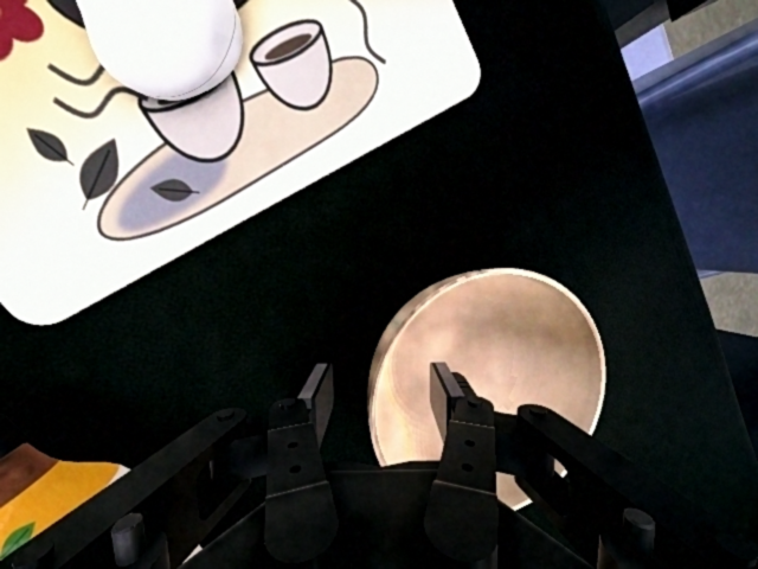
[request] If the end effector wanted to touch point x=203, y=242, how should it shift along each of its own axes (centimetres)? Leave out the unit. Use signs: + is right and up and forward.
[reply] [-8.8, +6.7, +1.7]
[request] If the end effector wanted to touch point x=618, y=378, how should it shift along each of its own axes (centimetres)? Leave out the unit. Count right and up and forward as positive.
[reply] [+17.4, -3.2, +8.1]
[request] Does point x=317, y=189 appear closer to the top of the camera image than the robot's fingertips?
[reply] yes
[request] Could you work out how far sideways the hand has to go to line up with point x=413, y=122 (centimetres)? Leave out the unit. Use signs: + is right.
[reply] +1.8
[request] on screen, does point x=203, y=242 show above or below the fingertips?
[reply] above
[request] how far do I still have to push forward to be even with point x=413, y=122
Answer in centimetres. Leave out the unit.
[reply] 4.3
